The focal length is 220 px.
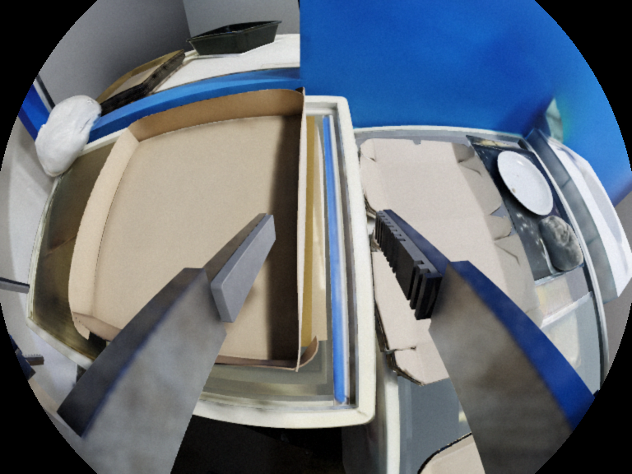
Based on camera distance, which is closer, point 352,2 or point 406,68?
point 352,2

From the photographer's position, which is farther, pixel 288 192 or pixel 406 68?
pixel 406 68

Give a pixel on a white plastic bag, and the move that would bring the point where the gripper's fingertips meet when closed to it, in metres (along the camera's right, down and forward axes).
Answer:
(84,137), offset (-0.793, -0.333, 0.306)

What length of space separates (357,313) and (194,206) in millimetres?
257

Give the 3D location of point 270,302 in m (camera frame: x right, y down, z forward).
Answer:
(-0.042, 0.060, 0.196)

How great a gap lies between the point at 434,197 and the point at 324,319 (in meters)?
0.344

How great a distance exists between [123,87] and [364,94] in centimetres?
100.2

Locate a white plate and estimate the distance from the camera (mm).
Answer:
(525,185), 400 mm

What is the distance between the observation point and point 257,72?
1.555 ft

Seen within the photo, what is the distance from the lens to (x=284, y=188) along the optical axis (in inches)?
9.21

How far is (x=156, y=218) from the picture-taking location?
22.6cm

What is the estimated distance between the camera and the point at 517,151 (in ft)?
1.470

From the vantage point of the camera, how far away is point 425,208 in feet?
1.318

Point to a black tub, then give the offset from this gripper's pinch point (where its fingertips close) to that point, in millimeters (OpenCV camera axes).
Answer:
(252, 30), offset (-252, -797, 479)

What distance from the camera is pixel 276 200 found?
229mm

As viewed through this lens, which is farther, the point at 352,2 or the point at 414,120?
the point at 414,120

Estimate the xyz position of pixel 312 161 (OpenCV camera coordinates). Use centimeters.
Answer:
(-0.4, -8.7, 24.8)

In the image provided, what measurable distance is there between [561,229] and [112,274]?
85.2 cm

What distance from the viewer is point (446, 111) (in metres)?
0.486

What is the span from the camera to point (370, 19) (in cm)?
29.4
